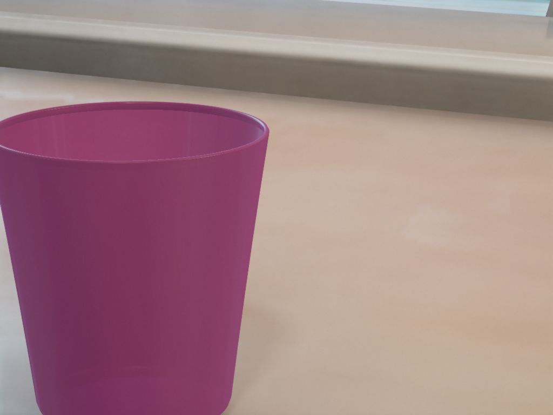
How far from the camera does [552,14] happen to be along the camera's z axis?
890 millimetres

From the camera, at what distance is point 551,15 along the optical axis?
0.890m
